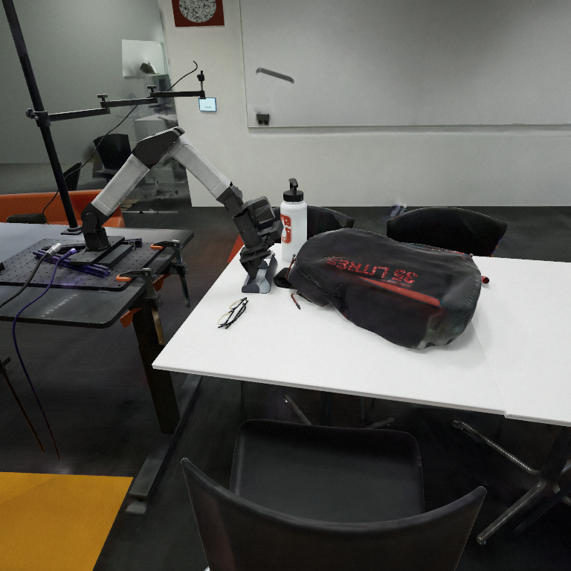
Measured from the camera, the closer of the surface at [91, 256] and the surface at [298, 346] is the surface at [298, 346].
The real-world distance between the surface at [322, 331] and the eyeglasses located at [227, 316] is approximately 256 mm.
Taking depth into account, the surface at [151, 156] and the surface at [91, 256] are 349 mm apart.
The estimated distance from the surface at [506, 557] to the surface at [298, 346] is 973 mm.
Measured point to point, the surface at [520, 545] and the surface at [463, 401] are 820 mm apart.
Looking through the camera, the eyeglasses located at [227, 316] is about 1023 mm away.
The range from the camera to the surface at [520, 545] is 1198 mm.
